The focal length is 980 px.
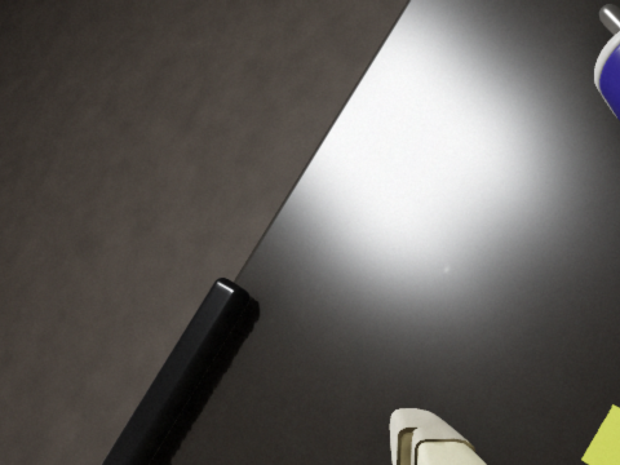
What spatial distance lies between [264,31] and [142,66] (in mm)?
254

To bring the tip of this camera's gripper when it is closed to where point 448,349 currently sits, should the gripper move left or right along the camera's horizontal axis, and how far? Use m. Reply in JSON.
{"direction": "right", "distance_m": 0.031}

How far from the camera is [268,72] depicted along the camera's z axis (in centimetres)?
143.2

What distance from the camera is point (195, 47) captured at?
5.113ft

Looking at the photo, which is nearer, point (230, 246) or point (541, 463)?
point (541, 463)

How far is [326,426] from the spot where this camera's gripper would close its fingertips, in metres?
0.08

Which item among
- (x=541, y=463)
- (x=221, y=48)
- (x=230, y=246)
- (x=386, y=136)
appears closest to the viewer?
(x=541, y=463)

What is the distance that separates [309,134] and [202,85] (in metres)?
0.26

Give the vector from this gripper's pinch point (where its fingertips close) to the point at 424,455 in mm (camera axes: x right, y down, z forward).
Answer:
(16, 1, -16)

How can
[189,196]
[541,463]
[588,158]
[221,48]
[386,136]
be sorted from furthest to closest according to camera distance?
1. [221,48]
2. [189,196]
3. [386,136]
4. [588,158]
5. [541,463]

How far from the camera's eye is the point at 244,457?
23.4 centimetres

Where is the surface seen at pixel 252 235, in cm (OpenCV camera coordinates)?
(-7.7, 0.4, 130.8)

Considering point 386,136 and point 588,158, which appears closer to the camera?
point 588,158

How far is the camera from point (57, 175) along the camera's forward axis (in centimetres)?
162.4

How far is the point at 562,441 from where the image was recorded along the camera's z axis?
193 millimetres

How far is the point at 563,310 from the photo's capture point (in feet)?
0.67

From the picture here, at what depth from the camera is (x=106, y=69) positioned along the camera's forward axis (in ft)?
5.50

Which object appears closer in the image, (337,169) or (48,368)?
(337,169)

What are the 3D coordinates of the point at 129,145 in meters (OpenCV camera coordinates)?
(-0.287, -0.139, 1.546)

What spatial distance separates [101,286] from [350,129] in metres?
1.23

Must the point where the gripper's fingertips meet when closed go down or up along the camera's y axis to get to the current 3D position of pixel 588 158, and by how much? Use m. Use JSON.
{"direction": "up", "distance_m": 0.046}

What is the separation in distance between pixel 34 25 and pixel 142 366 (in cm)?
87.0

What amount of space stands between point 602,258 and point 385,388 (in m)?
0.06

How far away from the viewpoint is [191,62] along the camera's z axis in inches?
60.90

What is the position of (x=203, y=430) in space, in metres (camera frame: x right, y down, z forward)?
(-0.027, 0.050, 0.245)

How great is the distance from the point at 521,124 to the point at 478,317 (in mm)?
48

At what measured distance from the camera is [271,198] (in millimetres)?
1318
